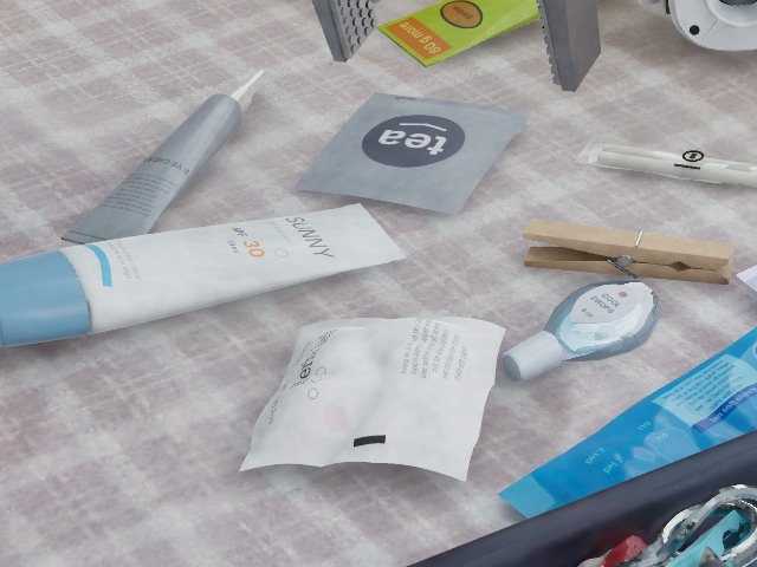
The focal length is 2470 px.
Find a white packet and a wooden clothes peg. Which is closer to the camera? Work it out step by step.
White packet: at (428, 412), depth ≈ 76.3 cm
Wooden clothes peg: at (675, 252), depth ≈ 84.4 cm
Depths: 76.3 < 84.4
Closer: white packet
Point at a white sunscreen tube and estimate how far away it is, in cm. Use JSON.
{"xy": [131, 264], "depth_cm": 84.2}
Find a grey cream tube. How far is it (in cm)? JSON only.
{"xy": [163, 171], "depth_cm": 92.0}
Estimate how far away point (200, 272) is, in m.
0.846
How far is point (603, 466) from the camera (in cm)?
74.9
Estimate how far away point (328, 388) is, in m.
0.766
